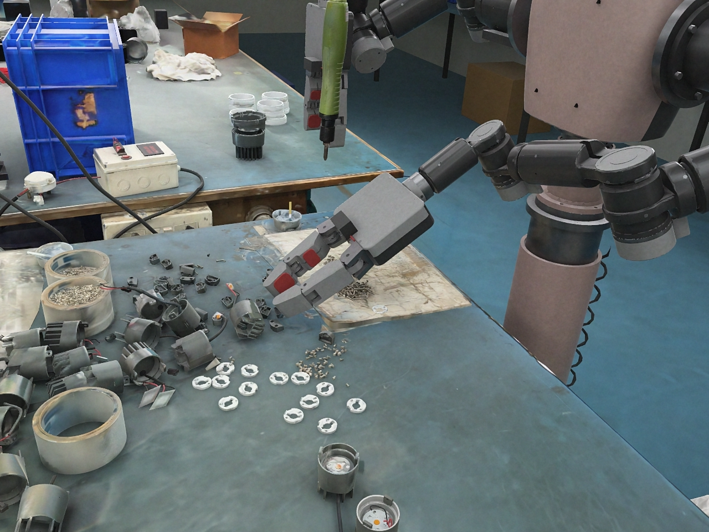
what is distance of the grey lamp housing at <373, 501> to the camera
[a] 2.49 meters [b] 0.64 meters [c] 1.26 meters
b
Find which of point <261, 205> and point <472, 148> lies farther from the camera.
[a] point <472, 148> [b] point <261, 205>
b
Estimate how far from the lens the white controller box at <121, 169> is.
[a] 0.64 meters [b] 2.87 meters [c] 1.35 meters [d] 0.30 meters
c
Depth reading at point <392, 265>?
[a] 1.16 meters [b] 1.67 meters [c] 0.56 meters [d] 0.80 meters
a
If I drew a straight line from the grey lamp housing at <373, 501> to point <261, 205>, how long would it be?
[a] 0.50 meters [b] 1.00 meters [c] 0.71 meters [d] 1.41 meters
b
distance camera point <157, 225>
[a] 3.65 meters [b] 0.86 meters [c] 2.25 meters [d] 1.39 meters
d
